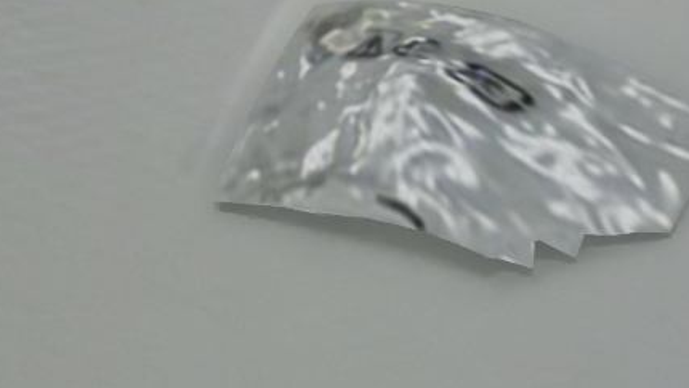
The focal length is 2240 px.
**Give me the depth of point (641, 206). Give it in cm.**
68.0cm

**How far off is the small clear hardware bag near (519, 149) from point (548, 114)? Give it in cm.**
2.0cm

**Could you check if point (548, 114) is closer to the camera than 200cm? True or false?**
true

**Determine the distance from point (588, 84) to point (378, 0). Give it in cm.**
8.1cm

